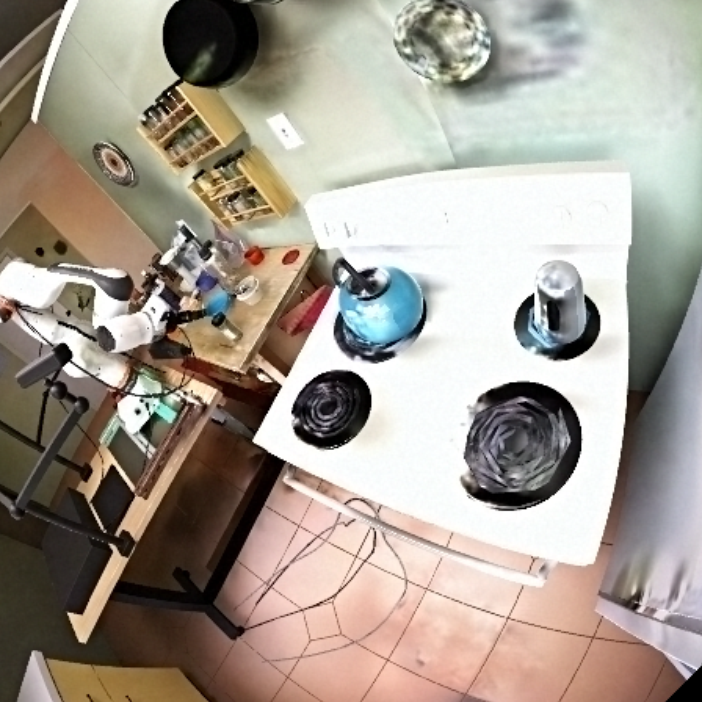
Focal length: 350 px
Now find how far the blue kettle at (383, 303) is from the frying pan at (212, 24). 0.723 meters
For this image, is the camera closer to the spot at pixel (254, 339) or not, when compared with the blue kettle at (383, 303)? Reply YES or NO. NO
Less than 1 meter from the camera: is that where the frying pan at (212, 24) is? Reply YES or NO. YES
